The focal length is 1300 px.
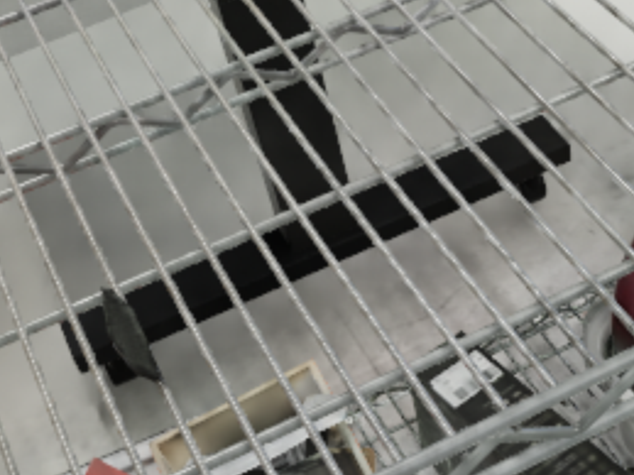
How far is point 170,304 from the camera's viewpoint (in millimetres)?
1435

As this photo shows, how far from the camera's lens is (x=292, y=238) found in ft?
4.71

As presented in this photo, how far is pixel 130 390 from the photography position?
1.49m

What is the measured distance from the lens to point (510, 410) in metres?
0.44

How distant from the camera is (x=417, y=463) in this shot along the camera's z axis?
1.412 ft

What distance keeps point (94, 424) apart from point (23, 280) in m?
0.28

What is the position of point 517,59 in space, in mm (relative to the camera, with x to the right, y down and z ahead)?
(278, -244, 1794)

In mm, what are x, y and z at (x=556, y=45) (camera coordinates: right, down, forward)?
(333, -266, 1801)

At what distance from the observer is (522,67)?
178.0 cm

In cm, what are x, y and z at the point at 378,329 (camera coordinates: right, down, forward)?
(2.3, 3.4, 48.5)

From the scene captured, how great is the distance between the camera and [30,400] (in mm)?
1508

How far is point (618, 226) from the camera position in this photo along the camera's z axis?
1525mm

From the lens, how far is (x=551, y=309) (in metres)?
0.47
